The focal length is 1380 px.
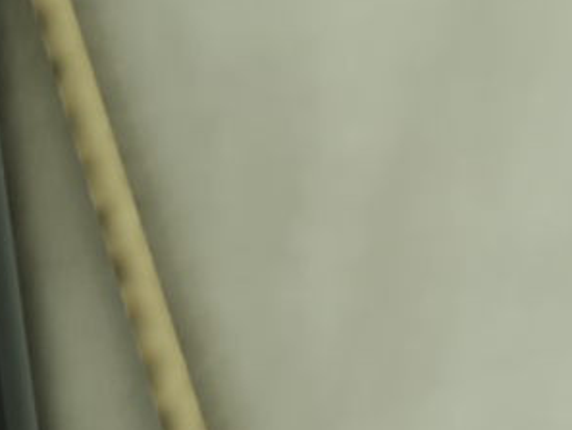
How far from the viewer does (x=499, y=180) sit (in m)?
0.171

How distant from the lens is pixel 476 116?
172 millimetres

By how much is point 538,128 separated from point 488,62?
1.0 cm

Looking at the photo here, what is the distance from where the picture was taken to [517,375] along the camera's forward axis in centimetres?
17.0

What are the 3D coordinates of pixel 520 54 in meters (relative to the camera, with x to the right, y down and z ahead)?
(0.030, -0.020, 0.172)

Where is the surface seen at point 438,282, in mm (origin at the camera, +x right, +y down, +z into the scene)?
(19, 8, 172)

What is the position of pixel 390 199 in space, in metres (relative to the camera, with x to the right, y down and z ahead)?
(0.013, -0.002, 0.173)

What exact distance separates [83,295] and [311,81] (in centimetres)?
4.0

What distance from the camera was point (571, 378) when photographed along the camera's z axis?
0.556 feet

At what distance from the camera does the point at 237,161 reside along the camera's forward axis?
17.5 cm

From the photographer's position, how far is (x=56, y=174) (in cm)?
17.8

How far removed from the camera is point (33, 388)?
17.7cm

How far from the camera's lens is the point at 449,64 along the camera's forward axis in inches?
6.80

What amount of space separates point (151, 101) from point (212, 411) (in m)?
0.040

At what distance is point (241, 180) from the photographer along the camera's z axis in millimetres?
175

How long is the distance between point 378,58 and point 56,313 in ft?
0.171
